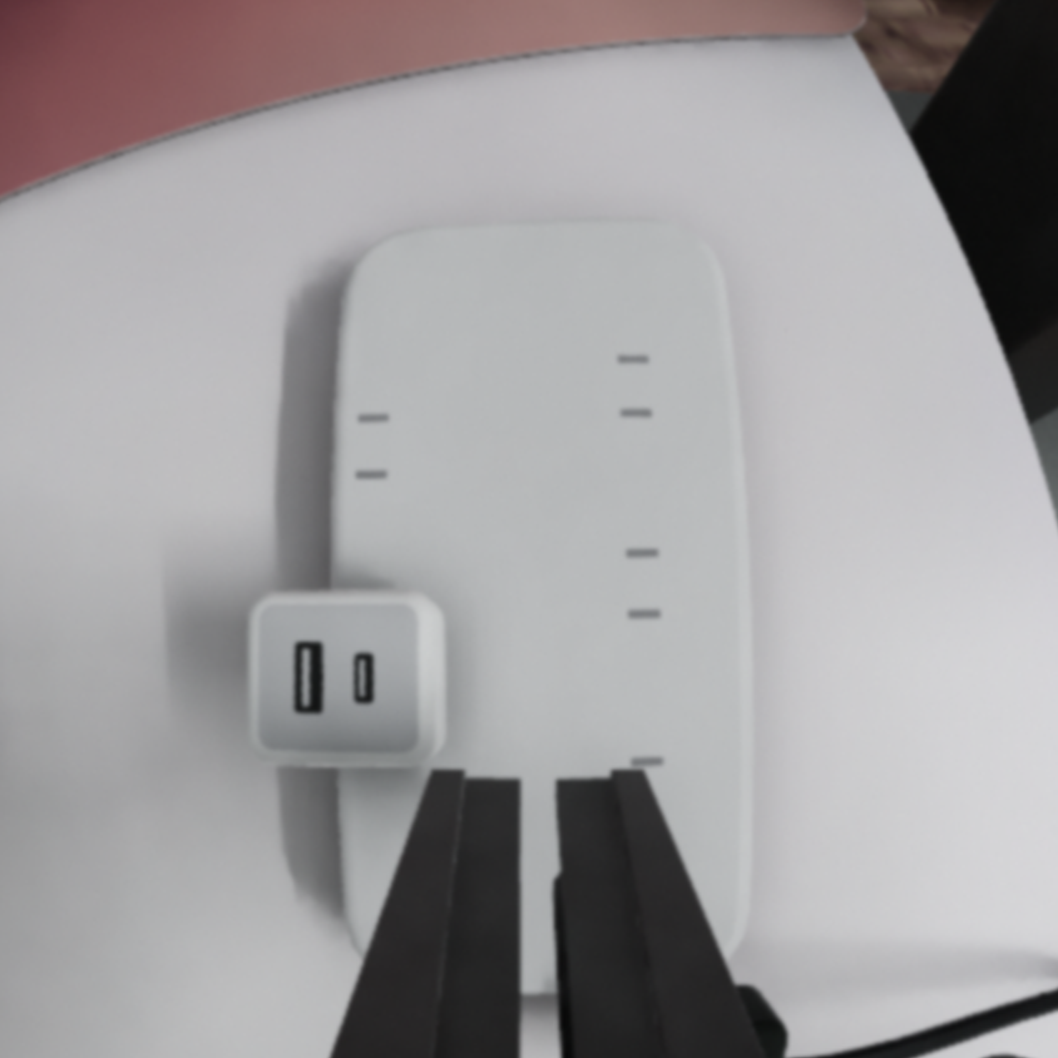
Query: Quick one: is the white charger @ (362,705) under 7 centimetres wide?
Result: Yes
